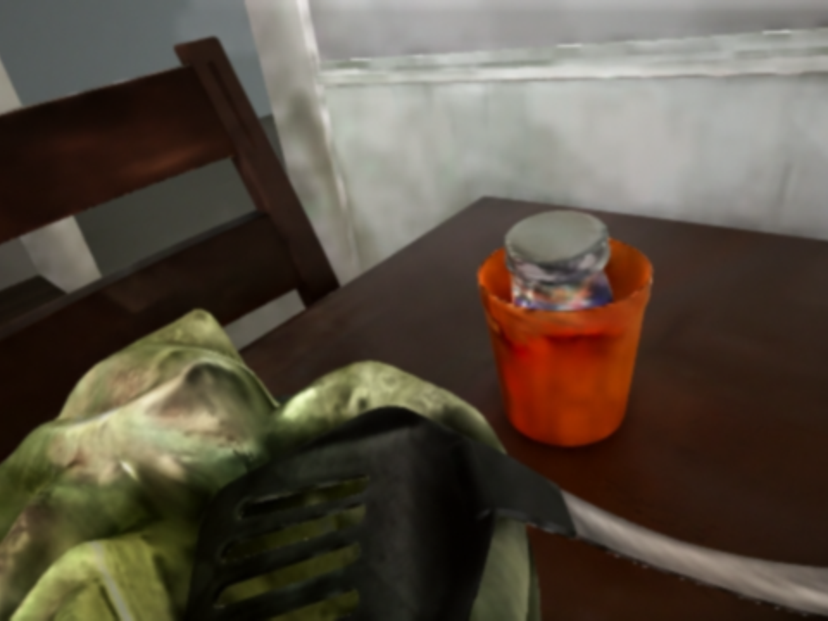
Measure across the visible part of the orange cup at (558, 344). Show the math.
True size ≈ 6.4 cm
Endpoints: (493, 350), (637, 338)
Size in the image = √((637 − 493)² + (350 − 338)²) = 144 px
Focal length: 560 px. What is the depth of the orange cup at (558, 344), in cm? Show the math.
Depth = focal length × true size ÷ size in the image = 560 × 6.4 ÷ 144 = 24.9 cm
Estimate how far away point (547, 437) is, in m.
0.28
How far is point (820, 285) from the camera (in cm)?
35.8
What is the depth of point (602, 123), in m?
0.50
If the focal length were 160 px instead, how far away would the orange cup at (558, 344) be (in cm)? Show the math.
Depth = focal length × true size ÷ size in the image = 160 × 6.4 ÷ 144 = 7.1 cm
